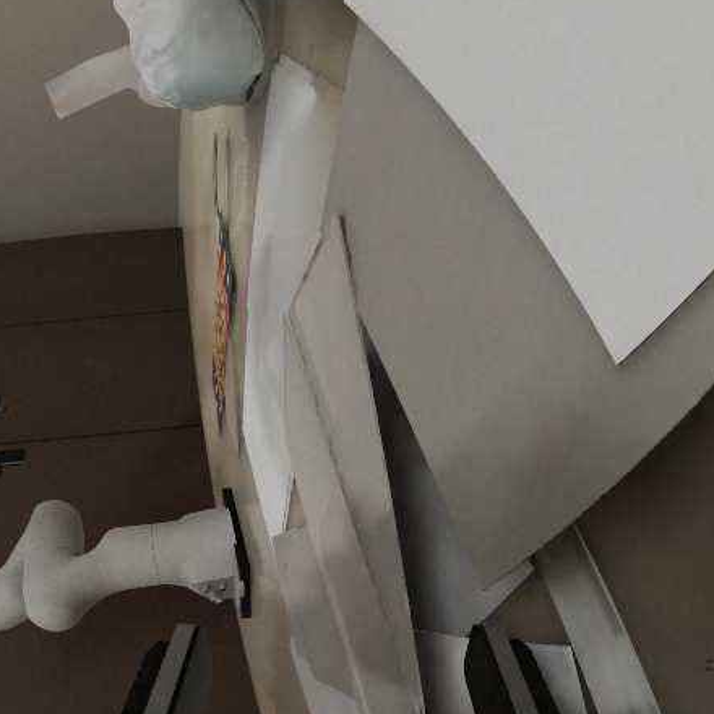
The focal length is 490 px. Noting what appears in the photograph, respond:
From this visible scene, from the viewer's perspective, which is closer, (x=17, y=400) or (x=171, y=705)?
(x=171, y=705)

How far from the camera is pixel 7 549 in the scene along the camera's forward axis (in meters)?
1.115

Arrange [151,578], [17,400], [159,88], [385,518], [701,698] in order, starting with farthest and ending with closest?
[17,400] > [151,578] > [159,88] > [385,518] > [701,698]

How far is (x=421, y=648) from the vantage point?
17.6 cm

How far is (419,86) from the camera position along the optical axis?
9.3cm

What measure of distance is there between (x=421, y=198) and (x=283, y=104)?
0.842ft

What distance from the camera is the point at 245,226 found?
48.7cm

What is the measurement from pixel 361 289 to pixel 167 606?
1.385 meters

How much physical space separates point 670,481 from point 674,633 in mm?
33

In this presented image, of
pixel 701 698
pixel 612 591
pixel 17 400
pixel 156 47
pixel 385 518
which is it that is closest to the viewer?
pixel 701 698

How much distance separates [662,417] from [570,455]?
0.018m

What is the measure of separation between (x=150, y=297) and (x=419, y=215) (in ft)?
6.176

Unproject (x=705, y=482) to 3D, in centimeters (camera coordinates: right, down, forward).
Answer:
(6.5, 2.3, 7.3)

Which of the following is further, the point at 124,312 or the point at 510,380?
the point at 124,312

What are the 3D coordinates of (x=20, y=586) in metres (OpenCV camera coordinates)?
(-0.605, 0.416, 0.666)

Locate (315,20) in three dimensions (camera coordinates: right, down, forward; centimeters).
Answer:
(-2.2, -19.9, 24.1)

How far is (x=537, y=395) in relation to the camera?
0.237 ft

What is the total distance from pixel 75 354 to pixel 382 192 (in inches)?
69.26

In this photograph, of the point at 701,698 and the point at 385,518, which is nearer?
the point at 701,698

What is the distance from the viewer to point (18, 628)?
3.276ft

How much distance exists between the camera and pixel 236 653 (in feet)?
3.827

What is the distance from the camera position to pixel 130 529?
734 mm

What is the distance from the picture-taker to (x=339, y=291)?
0.493 ft
